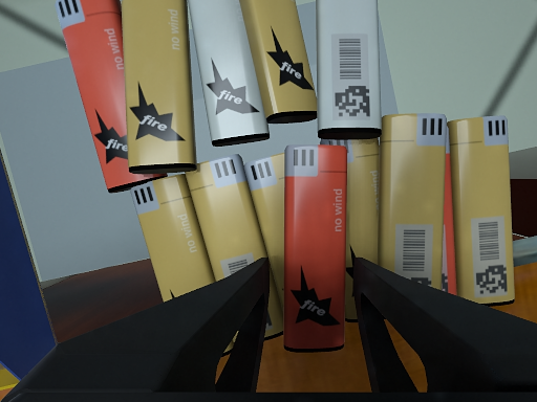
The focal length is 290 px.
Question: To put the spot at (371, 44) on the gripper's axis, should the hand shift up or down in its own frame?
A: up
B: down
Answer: A

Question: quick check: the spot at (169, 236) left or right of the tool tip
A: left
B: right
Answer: A

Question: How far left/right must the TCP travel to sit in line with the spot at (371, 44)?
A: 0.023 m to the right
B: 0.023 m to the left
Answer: A

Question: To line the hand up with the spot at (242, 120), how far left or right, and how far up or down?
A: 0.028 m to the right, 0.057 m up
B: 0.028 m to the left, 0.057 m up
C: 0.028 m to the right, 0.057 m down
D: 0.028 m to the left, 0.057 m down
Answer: B

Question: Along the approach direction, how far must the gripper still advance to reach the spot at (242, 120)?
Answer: 0.023 m

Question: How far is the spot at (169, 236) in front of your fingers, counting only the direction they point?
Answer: 0.010 m

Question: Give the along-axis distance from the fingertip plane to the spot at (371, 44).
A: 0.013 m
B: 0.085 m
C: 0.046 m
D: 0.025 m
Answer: D

